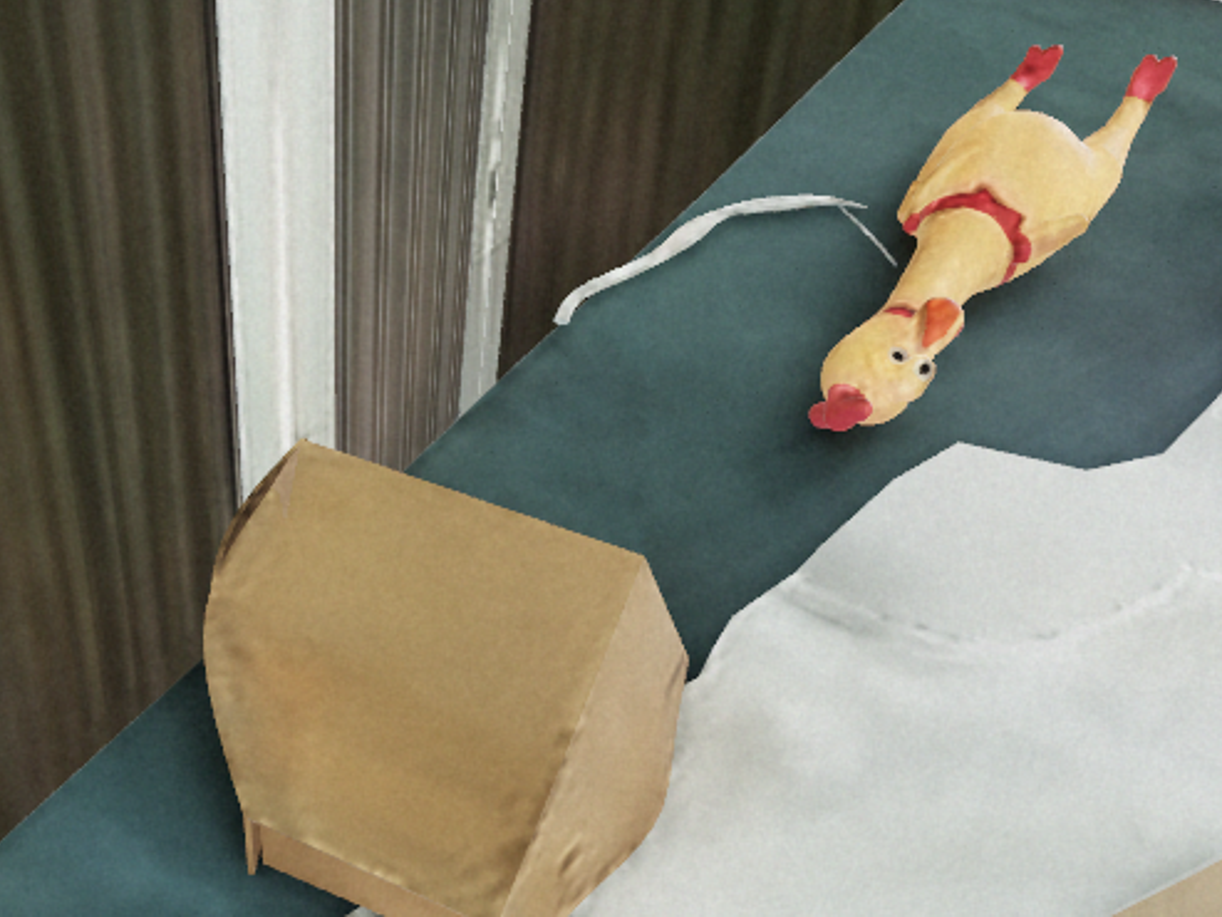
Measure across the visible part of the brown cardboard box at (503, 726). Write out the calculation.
Real size ≈ 15.2 cm
Edge pixels: (203, 633), (668, 777)
Size in pixels = sqrt((668 - 203)^2 + (777 - 633)^2) = 487 px
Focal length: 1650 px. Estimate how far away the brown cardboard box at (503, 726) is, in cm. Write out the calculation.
Distance = focal length * real size / size in pixels = 1650 * 15.2 / 487 = 51.5 cm
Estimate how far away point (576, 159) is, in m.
1.51
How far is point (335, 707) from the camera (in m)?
0.49
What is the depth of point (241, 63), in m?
0.87
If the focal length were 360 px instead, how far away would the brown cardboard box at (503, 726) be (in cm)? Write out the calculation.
Distance = focal length * real size / size in pixels = 360 * 15.2 / 487 = 11.2 cm
